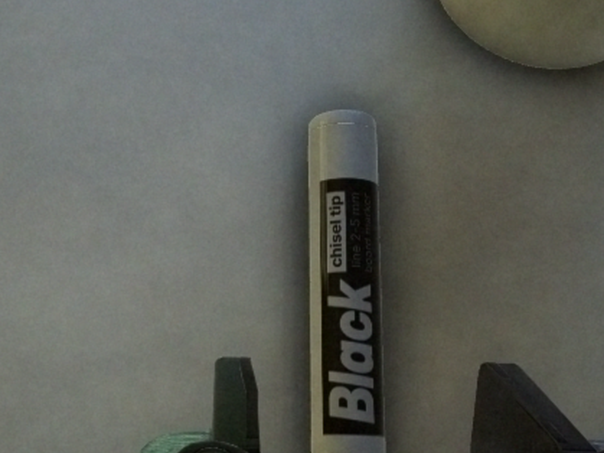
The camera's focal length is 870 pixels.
1. Looking through the gripper camera, what's the vertical distance between the gripper's aim line and the black marker at (348, 277) in centimeters? A rough figure will do. Don't use digits.
Up: one centimetre.
2. Please estimate how far the black marker at (348, 277) lies ahead of the gripper tips along its pointing axis. (in centimeters) A rough figure will do. Don't use digits.
Five centimetres.
